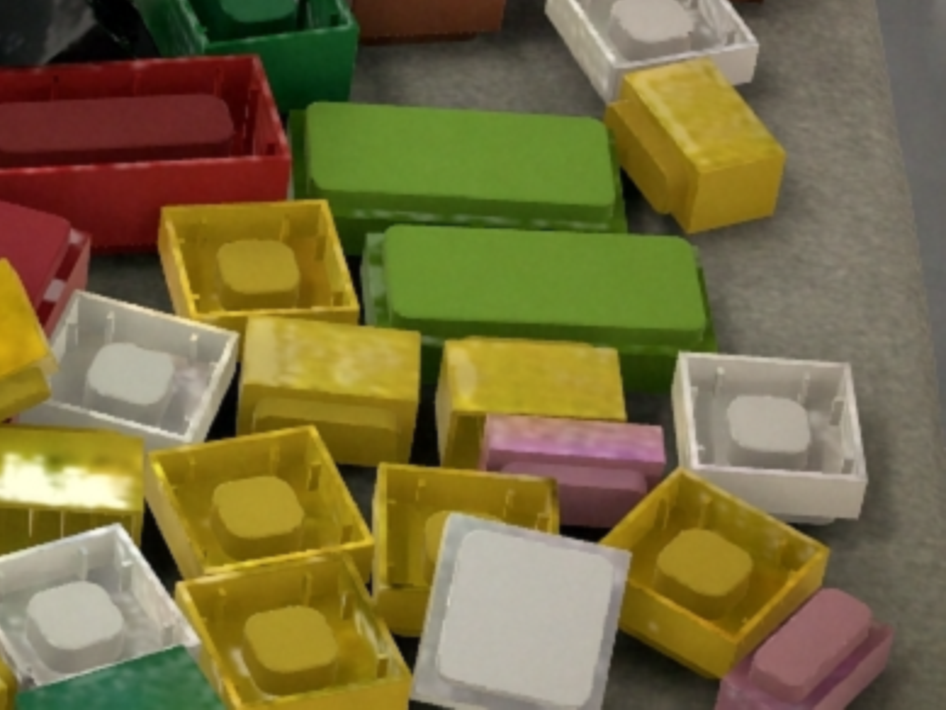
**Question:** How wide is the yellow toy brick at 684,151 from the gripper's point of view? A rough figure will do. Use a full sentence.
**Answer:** A grasp on the yellow toy brick at 684,151 requires a jaw opening of about 4 cm.

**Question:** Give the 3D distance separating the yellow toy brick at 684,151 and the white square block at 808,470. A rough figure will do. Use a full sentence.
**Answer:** distance from the yellow toy brick at 684,151 to the white square block at 808,470 is roughly 8 cm

